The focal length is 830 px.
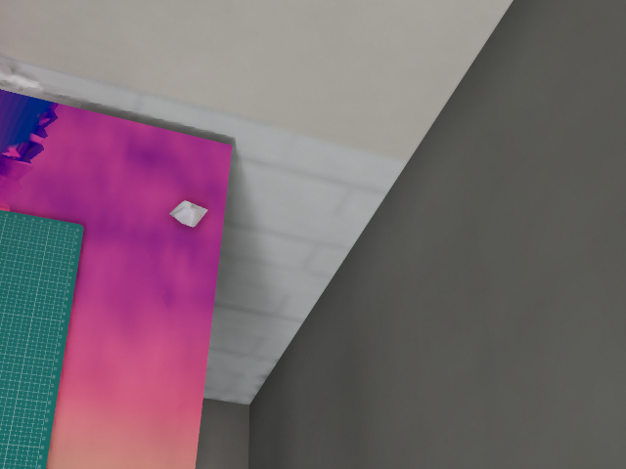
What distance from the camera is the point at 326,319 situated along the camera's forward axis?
1483 mm

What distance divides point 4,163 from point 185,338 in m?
0.320

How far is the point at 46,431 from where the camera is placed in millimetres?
841

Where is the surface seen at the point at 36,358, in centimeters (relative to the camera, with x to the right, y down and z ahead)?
(-29.4, 13.1, 88.6)

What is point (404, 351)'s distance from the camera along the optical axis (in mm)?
1146

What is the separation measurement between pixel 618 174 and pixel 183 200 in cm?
55.8

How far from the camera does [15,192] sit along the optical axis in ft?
3.319

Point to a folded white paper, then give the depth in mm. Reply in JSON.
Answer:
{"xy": [193, 216], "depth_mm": 1067}

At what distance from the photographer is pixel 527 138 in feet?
3.120

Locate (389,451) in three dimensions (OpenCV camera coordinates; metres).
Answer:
(0.104, 0.294, 1.125)

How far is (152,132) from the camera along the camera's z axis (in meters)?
1.157

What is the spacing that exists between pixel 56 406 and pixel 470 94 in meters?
0.652

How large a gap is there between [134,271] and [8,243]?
14.7cm

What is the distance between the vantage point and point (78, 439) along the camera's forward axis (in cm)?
85.2

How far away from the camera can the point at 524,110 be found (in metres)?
0.970

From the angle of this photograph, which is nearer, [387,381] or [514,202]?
[514,202]

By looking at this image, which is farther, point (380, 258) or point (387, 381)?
point (380, 258)

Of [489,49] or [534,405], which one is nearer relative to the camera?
[534,405]
